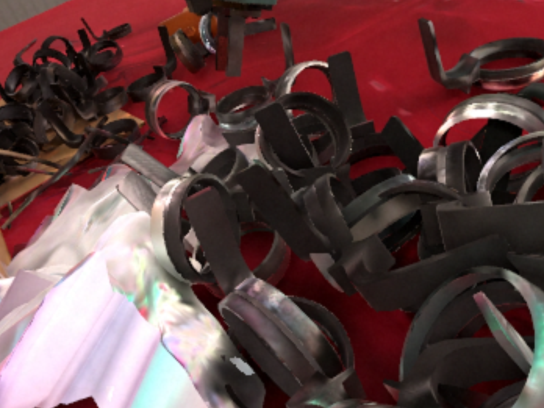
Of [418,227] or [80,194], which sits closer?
[418,227]

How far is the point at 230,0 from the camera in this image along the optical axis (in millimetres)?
461

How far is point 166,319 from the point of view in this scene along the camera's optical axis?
0.240 metres

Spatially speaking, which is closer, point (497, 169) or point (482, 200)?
point (482, 200)

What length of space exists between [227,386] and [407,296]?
0.335 ft

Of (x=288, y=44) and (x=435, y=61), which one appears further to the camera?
(x=288, y=44)

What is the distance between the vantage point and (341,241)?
0.823 feet

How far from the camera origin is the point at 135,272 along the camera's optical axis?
0.832 ft

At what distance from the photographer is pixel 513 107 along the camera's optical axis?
28.4cm

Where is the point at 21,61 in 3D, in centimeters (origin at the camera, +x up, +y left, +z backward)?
(27.0, 47.6, -80.4)

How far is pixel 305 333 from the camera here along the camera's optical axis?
19.9 cm

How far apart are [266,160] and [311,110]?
0.204 ft

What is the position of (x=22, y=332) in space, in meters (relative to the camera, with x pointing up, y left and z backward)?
(-0.062, 0.121, -0.207)

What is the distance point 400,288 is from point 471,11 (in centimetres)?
51.5

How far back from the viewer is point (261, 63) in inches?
26.84

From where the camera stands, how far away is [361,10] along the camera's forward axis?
72.5 cm
